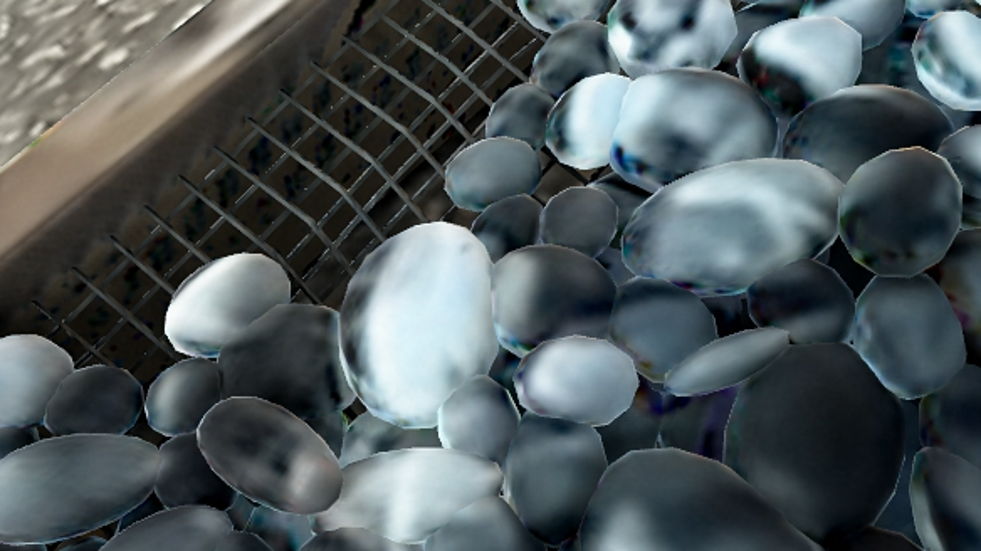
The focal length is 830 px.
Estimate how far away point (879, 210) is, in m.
0.110
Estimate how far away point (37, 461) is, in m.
0.125
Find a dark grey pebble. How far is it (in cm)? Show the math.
Location: (909, 236)
Edge pixels: (845, 244), (958, 180)
Span in the image = √((958 − 845)² + (244 − 180)²) = 130 px
Actual span ≈ 1.7 cm
Distance from the camera = focal length × actual span ÷ span in the image = 830 × 1.7 ÷ 130 = 10.9 cm
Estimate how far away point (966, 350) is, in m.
0.107
